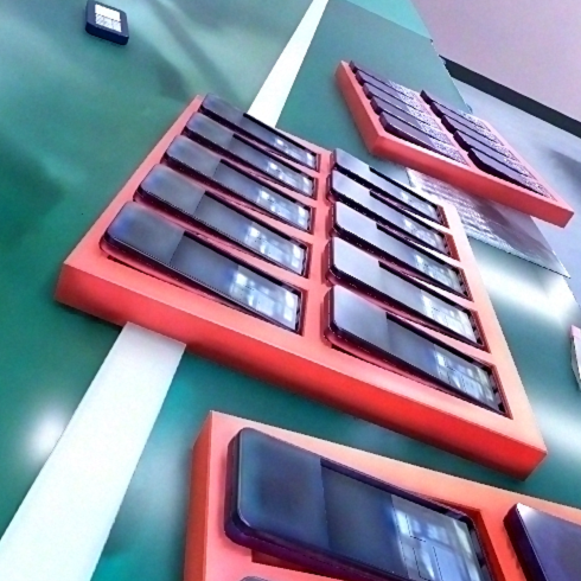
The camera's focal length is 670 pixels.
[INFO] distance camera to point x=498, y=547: 308 mm
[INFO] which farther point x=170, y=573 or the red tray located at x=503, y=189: The red tray located at x=503, y=189
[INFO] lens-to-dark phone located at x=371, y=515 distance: 287 mm
